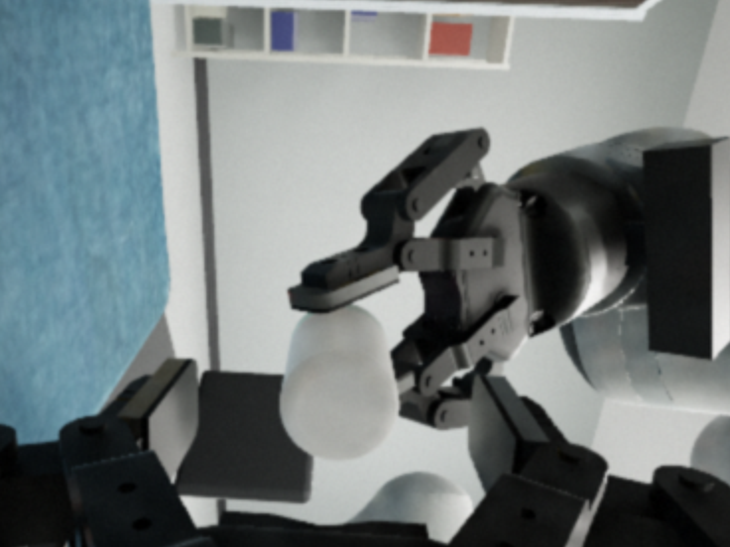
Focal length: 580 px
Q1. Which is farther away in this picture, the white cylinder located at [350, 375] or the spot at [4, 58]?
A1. the spot at [4, 58]

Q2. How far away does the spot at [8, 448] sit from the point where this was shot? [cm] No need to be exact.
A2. 10 centimeters

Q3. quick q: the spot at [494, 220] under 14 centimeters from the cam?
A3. nope

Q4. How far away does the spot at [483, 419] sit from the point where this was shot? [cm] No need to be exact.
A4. 14 centimeters

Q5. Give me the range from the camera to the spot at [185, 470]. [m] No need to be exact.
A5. 1.55 meters

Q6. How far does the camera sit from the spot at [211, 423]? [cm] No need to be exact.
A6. 167 centimeters

